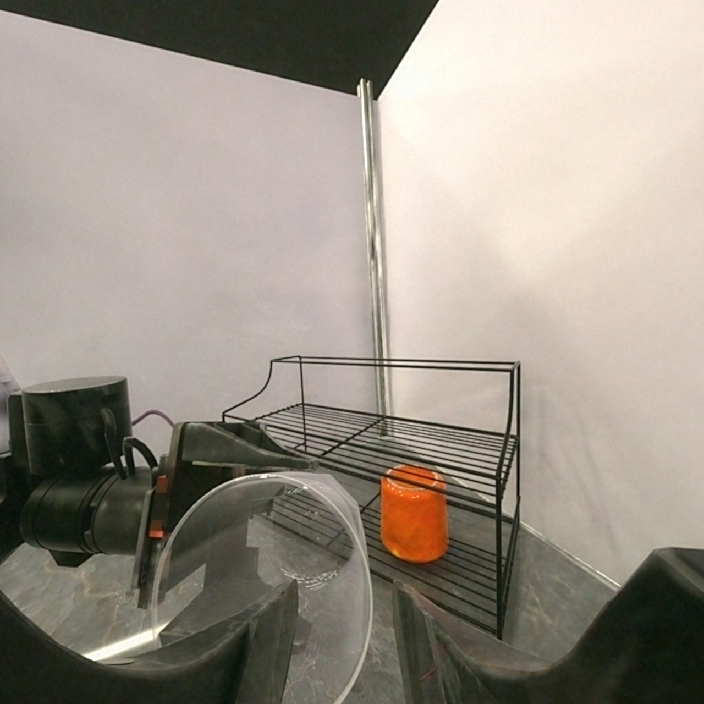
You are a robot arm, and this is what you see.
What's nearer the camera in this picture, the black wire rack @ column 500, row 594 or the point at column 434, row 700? point at column 434, row 700
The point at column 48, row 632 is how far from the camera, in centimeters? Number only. 30.8
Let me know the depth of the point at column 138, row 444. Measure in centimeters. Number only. 18.2
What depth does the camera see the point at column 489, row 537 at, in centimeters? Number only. 41.5
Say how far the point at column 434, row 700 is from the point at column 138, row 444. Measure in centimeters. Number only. 19.2
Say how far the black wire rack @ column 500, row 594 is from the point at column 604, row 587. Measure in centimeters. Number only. 17.2
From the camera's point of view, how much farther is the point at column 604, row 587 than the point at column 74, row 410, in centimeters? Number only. 14.1
